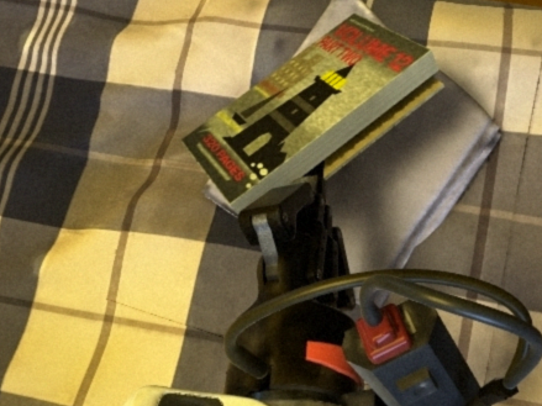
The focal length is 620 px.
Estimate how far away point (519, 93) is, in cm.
56.1
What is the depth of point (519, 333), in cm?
19.6
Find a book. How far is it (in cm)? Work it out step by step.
Location: (324, 85)
Edges: (216, 187), (414, 42)
Size in pixels = sqrt((414 - 216)^2 + (187 - 42)^2) = 245 px
Real size ≈ 17.1 cm
Distance from the camera = focal length * real size / size in pixels = 620 * 17.1 / 245 = 43.3 cm
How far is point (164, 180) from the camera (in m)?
0.588
